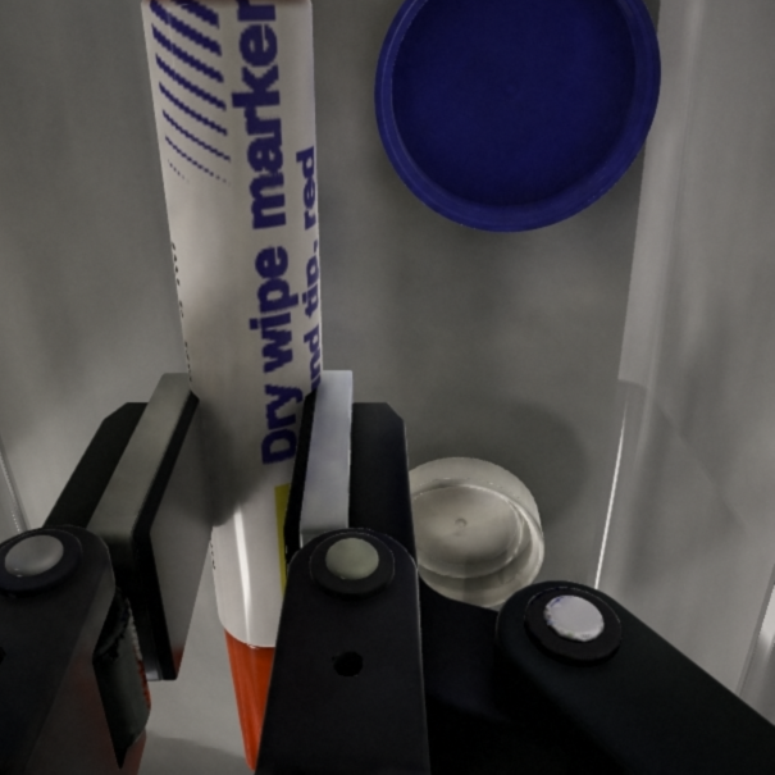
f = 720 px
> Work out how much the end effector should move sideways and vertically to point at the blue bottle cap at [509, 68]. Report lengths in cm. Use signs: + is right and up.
(3.7, 4.7)
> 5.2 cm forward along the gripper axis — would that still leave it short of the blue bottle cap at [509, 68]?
no
